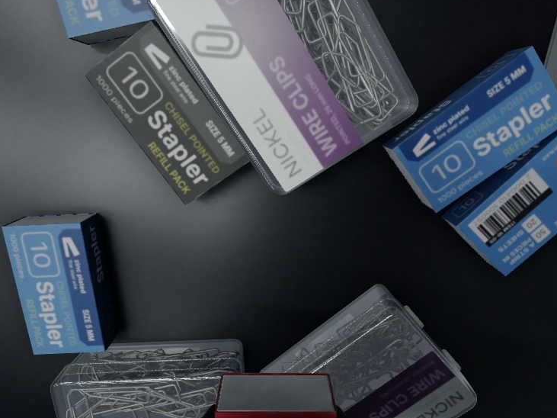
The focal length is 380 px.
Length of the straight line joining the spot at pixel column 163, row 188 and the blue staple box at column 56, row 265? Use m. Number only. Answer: 0.045
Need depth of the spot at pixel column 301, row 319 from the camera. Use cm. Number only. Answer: 15.3
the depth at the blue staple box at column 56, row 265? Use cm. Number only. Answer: 13.2
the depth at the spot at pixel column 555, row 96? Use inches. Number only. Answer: 4.6
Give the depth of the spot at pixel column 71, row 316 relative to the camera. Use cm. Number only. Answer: 13.7
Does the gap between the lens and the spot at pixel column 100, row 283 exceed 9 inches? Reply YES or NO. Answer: NO
